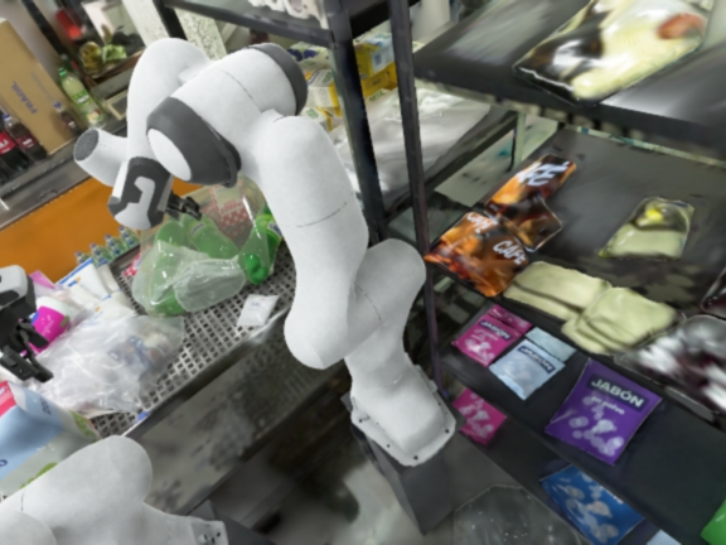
What distance is there between the cream pack @ (566,284) and the coffee pack @ (536,221)? Tell me briefly.
Straight line: 18 centimetres.

Tell me the distance from the camera to the coffee pack @ (536,221). Tell me briefly.
Approximately 92 centimetres.

Find the distance between the cream pack @ (566,284) and the camera. Tell me briefly.
About 79 centimetres from the camera.

Could you estimate how far pixel (86,263) is from the camera? Tell me briefly.
Approximately 130 centimetres.

Depth reading at pixel (624,42)? Tell me briefly.
Around 52 centimetres.

